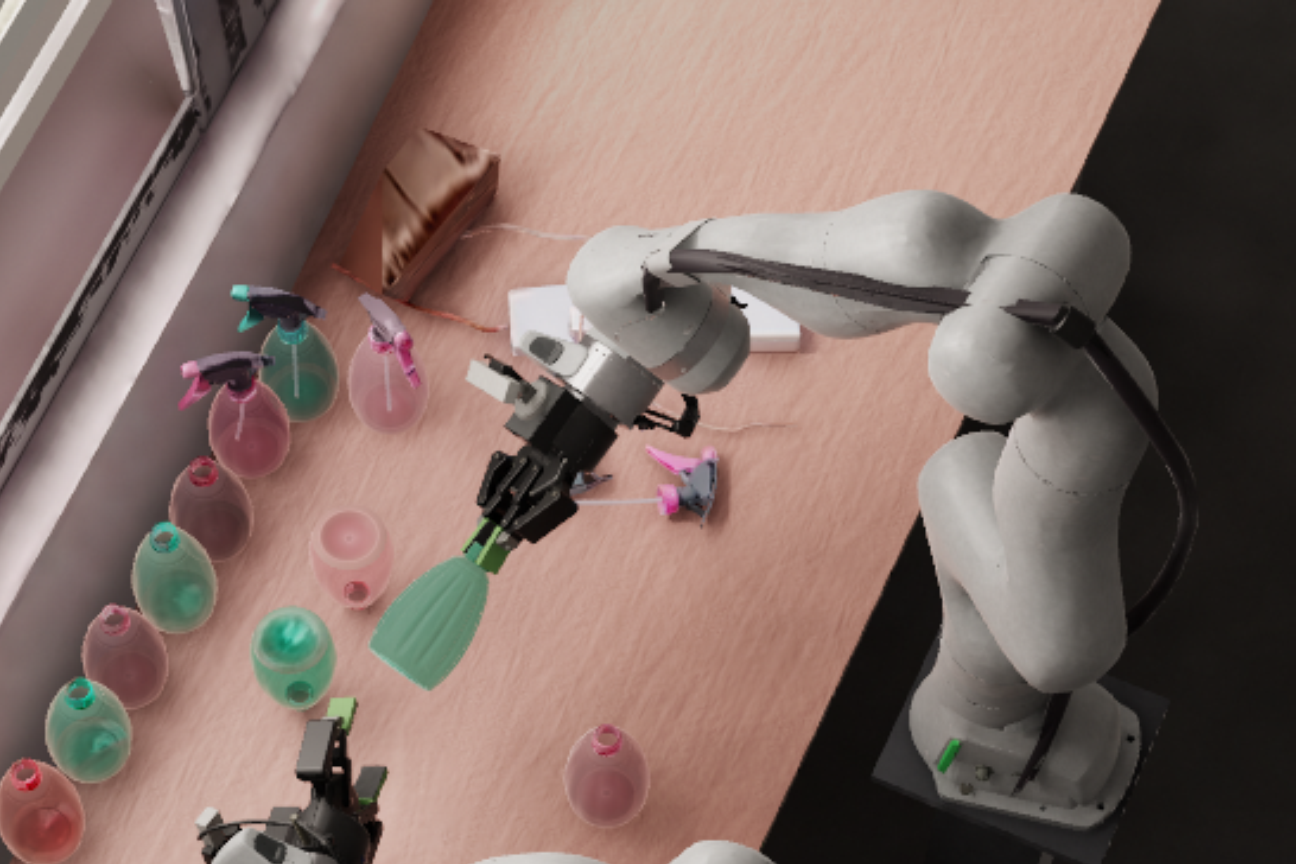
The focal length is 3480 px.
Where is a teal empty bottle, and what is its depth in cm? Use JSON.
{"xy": [404, 642], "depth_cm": 319.3}
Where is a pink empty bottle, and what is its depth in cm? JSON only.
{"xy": [115, 642], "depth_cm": 333.9}
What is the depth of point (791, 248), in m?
2.94
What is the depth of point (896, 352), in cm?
361.5
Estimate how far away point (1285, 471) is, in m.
4.39
